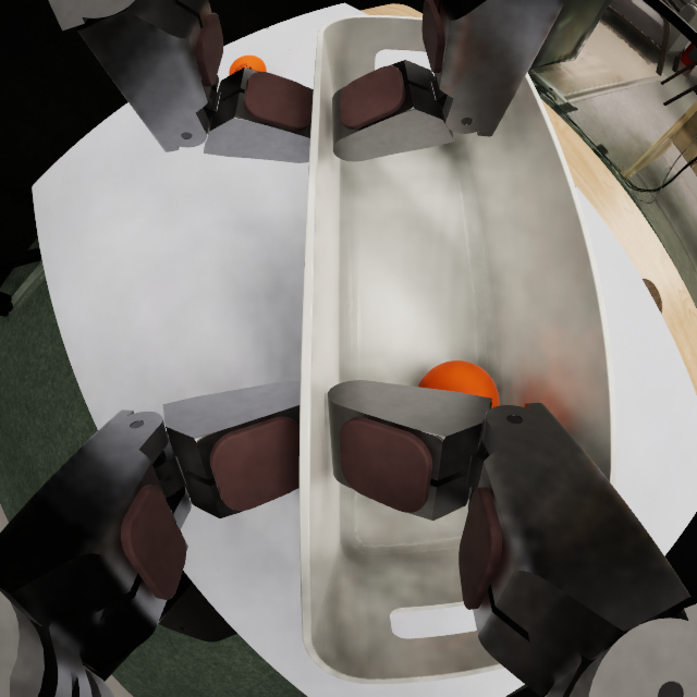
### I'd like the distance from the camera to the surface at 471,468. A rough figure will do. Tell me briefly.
Its depth is about 9 centimeters.

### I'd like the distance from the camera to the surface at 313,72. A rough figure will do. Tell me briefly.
Its depth is about 29 centimeters.

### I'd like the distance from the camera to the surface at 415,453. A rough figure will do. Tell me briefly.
Its depth is about 9 centimeters.

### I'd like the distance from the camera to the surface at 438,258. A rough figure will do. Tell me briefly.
Its depth is about 19 centimeters.

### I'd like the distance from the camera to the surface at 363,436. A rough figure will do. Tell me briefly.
Its depth is about 10 centimeters.

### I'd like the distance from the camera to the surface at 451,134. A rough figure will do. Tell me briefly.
Its depth is about 12 centimeters.

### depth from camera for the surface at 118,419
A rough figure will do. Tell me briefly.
Depth: 9 centimeters.

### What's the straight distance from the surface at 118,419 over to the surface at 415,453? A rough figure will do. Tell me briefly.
9 centimeters

